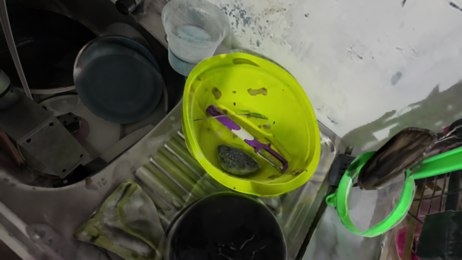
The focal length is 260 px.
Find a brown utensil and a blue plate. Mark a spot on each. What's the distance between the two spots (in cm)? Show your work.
Brown utensil: at (389, 160), depth ≈ 38.8 cm
Blue plate: at (126, 93), depth ≈ 56.3 cm
Offset across the image ≈ 48.3 cm
Depth offset = 56.3 − 38.8 = 17.5 cm
Distance = √(offset across the image² + depth offset²) = √(48.3² + 17.5²) = 51.4 cm
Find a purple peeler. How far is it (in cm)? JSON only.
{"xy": [240, 134], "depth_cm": 45.0}
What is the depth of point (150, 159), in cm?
41.9
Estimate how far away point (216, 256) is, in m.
0.299
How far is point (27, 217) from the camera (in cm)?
33.3
